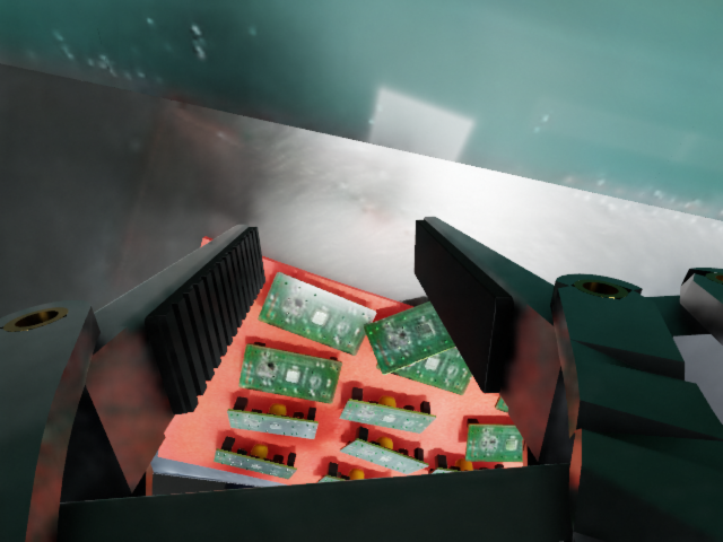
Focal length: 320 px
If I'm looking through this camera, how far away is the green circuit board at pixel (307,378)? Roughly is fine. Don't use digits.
eight inches
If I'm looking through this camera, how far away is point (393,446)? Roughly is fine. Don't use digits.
nine inches
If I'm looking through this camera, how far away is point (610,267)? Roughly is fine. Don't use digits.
seven inches
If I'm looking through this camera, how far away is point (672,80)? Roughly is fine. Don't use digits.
five inches
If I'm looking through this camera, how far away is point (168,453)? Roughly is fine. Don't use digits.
ten inches
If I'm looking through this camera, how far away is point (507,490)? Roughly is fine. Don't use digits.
one inch
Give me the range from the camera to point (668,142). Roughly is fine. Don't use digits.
six inches
